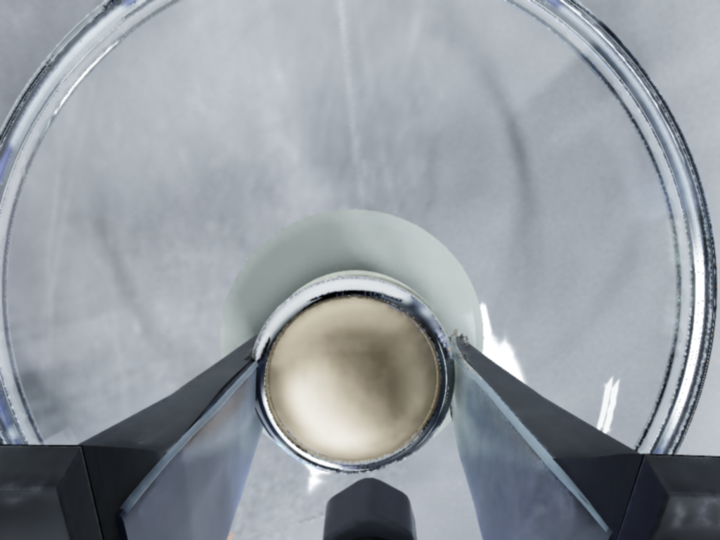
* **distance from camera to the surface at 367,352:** 4.2 inches
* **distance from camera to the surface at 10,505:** 2.0 inches
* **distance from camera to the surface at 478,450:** 4.0 inches
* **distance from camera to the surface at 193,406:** 3.5 inches
